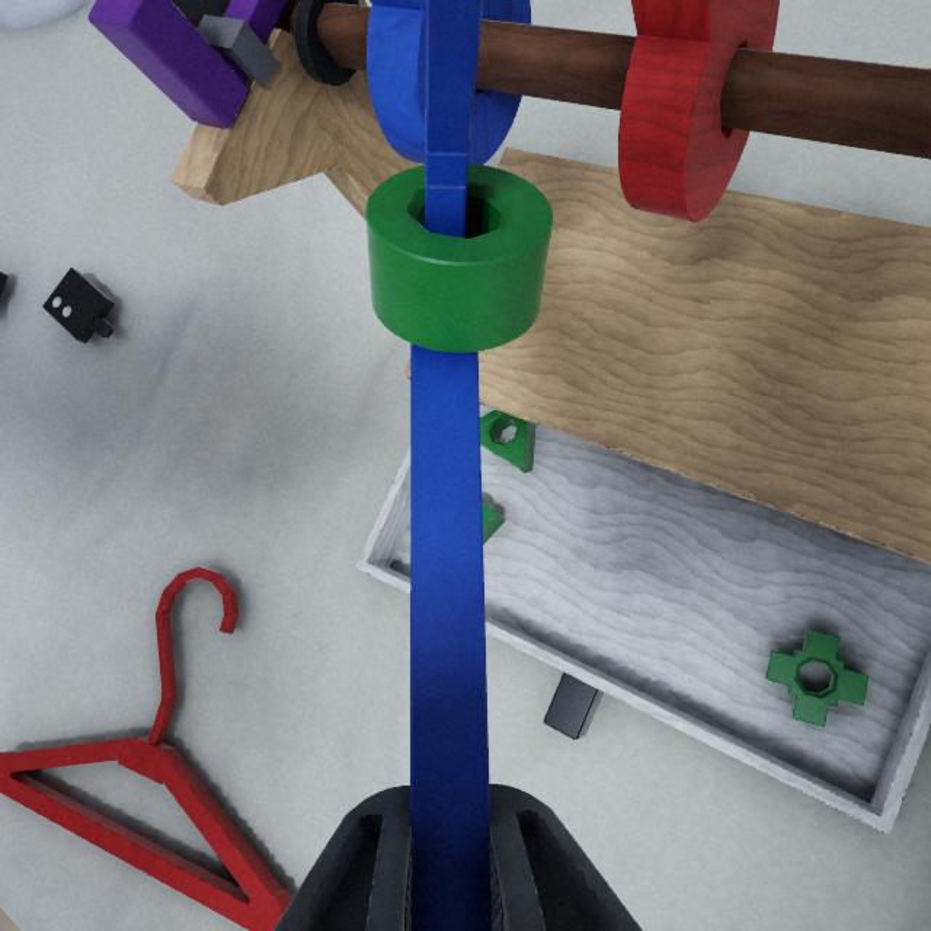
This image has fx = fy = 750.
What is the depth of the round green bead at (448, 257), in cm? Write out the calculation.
Real span ≈ 2.3 cm
Endpoints: (368, 257), (548, 257)
Span in the image = 548 − 368 = 180 px
Distance from the camera = focal length × real span ÷ span in the image = 750 × 2.3 ÷ 180 = 9.6 cm
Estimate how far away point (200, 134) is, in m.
0.192
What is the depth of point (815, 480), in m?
0.253
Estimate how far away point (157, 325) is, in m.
0.441
